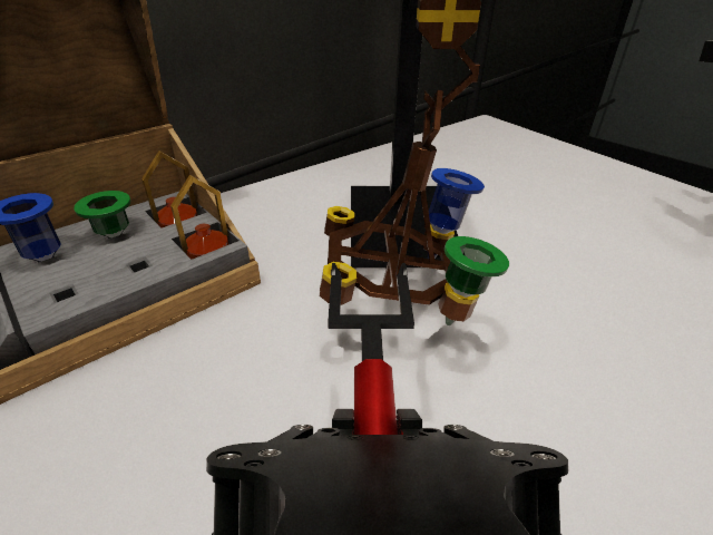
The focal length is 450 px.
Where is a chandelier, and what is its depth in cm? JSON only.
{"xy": [418, 181], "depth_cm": 31.2}
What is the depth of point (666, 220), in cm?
51.8
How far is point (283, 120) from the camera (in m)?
1.03
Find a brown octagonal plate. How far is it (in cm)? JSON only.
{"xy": [459, 15], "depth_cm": 25.5}
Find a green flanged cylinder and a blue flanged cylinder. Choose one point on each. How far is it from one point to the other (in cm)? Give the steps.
Green flanged cylinder: pixel (462, 279), depth: about 30.0 cm
Blue flanged cylinder: pixel (442, 204), depth: about 36.8 cm
Gap in the image plane: about 5.9 cm
Depth gap = 36.8 - 30.0 = 6.8 cm
Straight-line distance = sqrt(gap in the image plane^2 + depth gap^2) = sqrt(5.9^2 + 6.8^2) = 9.0 cm
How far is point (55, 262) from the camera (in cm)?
37.1
